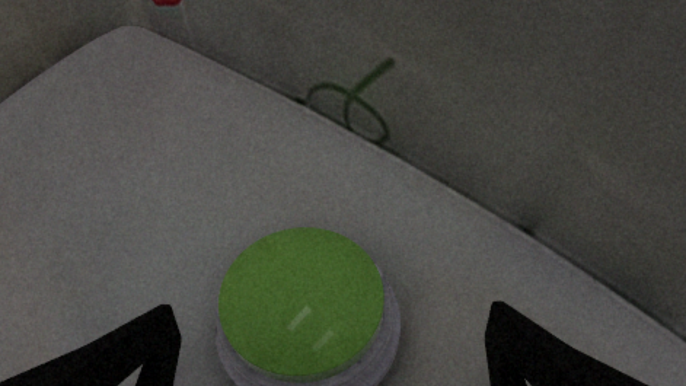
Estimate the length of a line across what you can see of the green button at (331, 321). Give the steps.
Real span ≈ 8.2 cm
Endpoints: (215, 321), (400, 321)
Span in pixels = 400 − 215 = 185 px
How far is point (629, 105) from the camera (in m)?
0.154
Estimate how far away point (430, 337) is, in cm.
20.9
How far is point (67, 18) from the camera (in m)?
0.358
